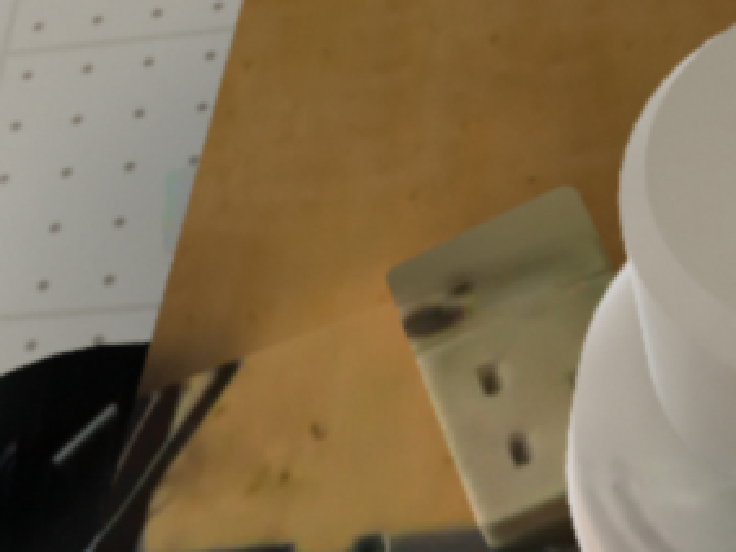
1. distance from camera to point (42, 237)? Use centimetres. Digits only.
154.2
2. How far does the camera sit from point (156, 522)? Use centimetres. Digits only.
46.4
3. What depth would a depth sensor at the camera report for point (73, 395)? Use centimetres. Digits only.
94.3
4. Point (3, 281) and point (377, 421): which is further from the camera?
point (3, 281)
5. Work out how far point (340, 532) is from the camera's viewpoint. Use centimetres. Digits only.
44.8
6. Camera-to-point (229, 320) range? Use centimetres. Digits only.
49.5
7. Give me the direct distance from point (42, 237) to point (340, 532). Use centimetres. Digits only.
113.5
